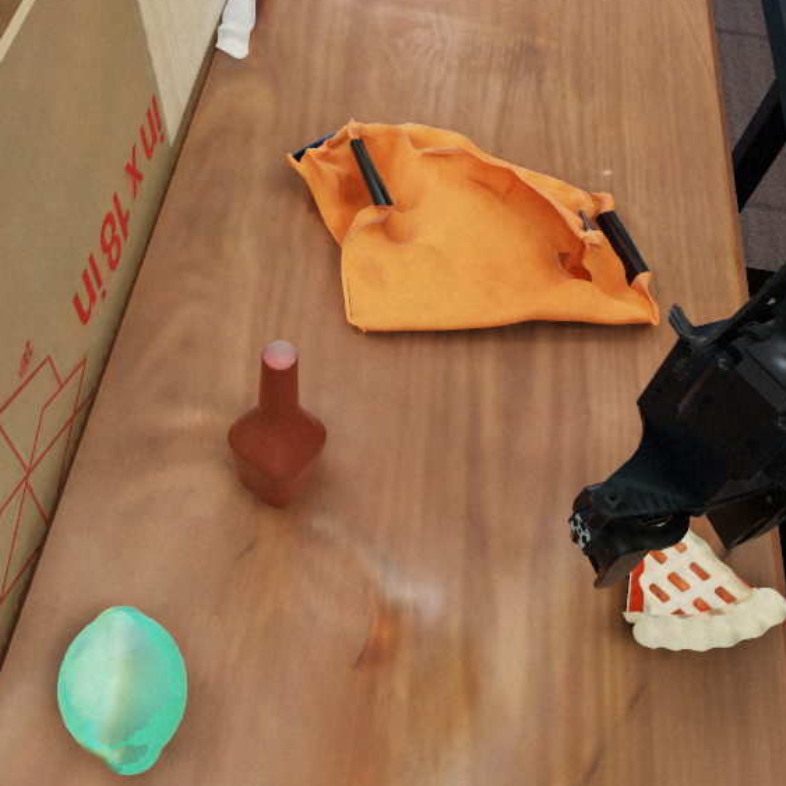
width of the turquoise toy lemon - 51 millimeters
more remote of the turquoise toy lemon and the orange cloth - the orange cloth
